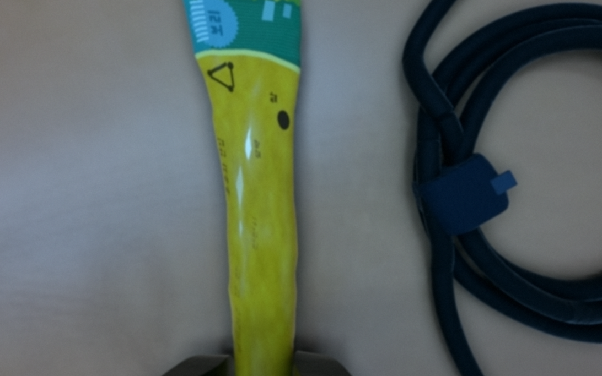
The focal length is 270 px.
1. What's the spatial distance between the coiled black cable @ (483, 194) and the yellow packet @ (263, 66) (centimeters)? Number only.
5.5
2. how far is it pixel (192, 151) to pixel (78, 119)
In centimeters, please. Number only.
3.0
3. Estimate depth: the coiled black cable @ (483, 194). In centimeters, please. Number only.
5.6
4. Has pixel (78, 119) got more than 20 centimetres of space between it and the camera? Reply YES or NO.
NO
